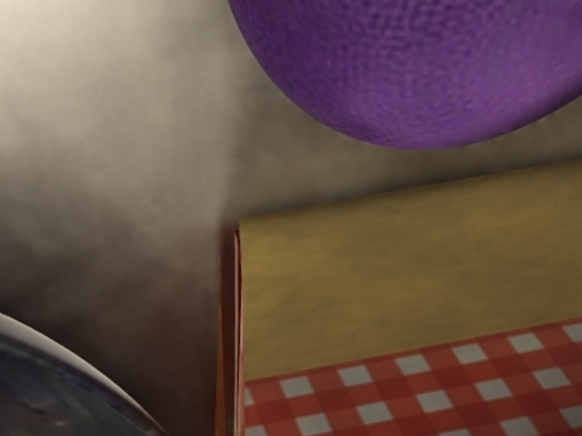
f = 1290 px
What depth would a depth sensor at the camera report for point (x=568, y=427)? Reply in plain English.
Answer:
222 millimetres.
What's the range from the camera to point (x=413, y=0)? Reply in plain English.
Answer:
Estimated at 181 millimetres.
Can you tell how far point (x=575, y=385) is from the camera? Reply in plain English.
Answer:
Estimated at 231 millimetres.
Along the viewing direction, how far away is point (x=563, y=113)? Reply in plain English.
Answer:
Depth: 288 millimetres.
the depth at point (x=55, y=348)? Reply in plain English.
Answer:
Approximately 251 millimetres.
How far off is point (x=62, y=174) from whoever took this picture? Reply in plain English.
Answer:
Roughly 261 millimetres.
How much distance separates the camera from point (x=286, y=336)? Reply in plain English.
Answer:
It's about 246 millimetres away.
